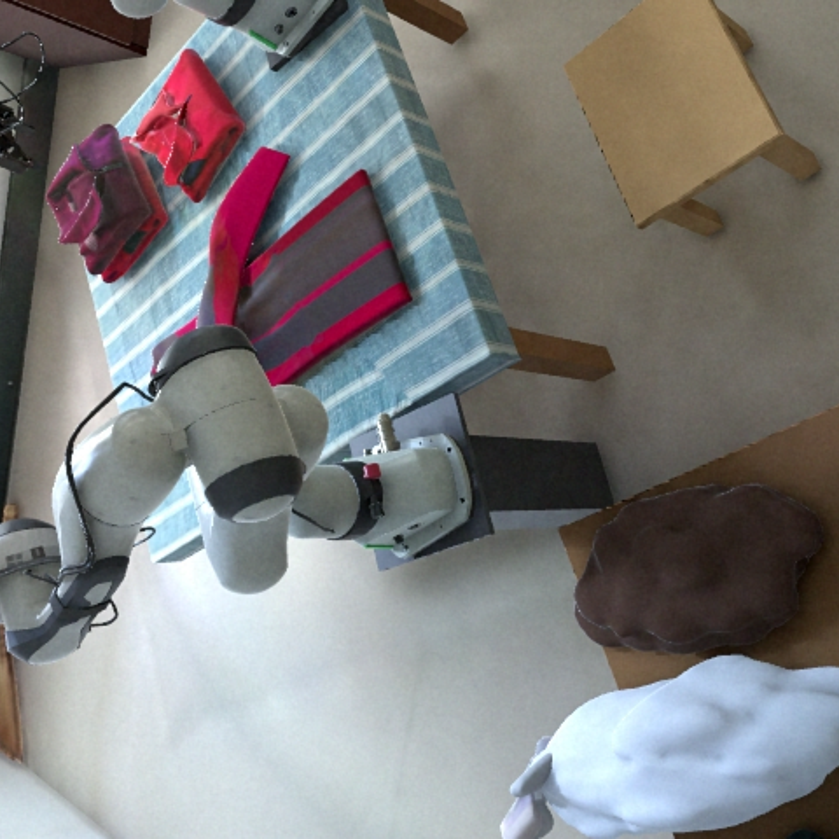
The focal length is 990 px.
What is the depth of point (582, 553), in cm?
164.2
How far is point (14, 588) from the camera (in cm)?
122.3
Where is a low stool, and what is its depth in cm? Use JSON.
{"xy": [686, 84], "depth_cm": 157.1}
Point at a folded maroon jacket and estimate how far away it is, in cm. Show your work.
Location: (110, 196)
Edges: (73, 147), (115, 253)
Span in pixels = √((115 - 73)² + (253 - 147)²) = 114 px
Real span ≈ 24.0 cm
Depth = focal length × real span / span in pixels = 990 × 24.0 / 114 = 208.4 cm
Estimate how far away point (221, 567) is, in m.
1.304
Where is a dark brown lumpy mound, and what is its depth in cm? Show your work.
Location: (684, 565)
Edges: (584, 569), (804, 569)
Span in pixels = 804 - 584 = 220 px
Real span ≈ 31.3 cm
Depth = focal length × real span / span in pixels = 990 × 31.3 / 220 = 140.8 cm
